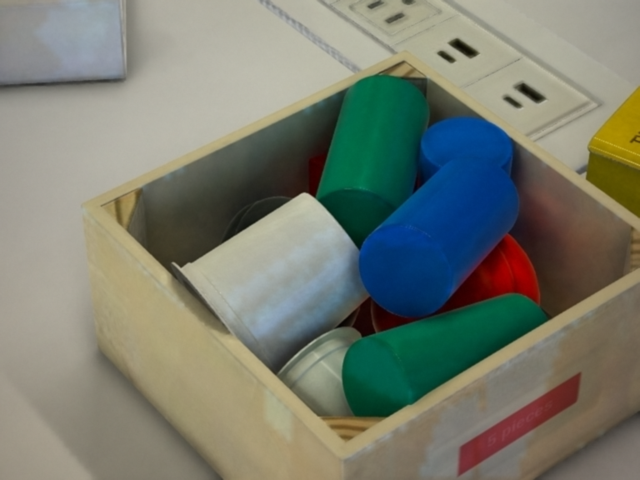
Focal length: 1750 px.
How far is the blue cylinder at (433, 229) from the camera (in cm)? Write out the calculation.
Real size ≈ 2.8 cm
Opposite edges: (405, 201), (474, 270)
Size in the image = sqrt((474 - 405)^2 + (270 - 201)^2) = 98 px
Depth = focal length * real size / size in the image = 1750 * 2.8 / 98 = 50.0 cm
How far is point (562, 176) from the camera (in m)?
0.551
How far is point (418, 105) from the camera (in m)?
0.574
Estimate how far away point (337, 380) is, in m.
0.507
